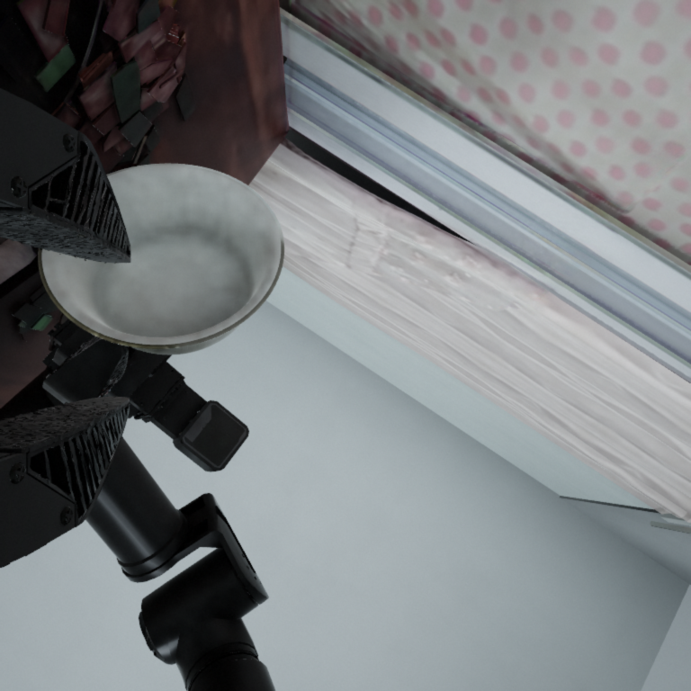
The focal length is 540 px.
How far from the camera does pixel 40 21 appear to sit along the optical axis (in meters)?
0.399

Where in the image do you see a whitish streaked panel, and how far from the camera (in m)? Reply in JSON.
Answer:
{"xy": [579, 405], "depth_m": 1.269}

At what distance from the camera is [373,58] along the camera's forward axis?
0.841 m

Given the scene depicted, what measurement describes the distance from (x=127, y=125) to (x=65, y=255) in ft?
1.099

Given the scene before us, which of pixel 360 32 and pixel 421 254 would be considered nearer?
pixel 360 32

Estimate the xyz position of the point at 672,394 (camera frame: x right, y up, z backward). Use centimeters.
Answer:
(57.0, -8.6, -94.2)

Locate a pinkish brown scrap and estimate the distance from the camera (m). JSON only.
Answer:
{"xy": [32, 10], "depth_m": 0.389}

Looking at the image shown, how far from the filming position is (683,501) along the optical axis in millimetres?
1407

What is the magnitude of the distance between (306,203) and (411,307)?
383 mm

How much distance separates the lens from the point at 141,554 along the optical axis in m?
0.557

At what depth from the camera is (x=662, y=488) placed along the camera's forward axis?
1411 millimetres

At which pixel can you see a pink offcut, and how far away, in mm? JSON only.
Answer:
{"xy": [58, 27], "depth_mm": 414}

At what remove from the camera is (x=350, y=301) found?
1.594 m

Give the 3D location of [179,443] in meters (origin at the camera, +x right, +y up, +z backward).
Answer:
(-0.136, -0.080, -0.442)

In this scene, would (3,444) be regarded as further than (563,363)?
No

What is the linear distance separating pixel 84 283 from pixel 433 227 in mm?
759

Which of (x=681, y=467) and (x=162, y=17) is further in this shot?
(x=681, y=467)

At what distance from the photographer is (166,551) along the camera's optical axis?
0.566 meters

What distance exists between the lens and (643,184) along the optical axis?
2.417 ft

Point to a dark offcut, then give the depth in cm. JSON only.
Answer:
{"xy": [186, 96], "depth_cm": 61.7}

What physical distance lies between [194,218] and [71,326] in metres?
0.181
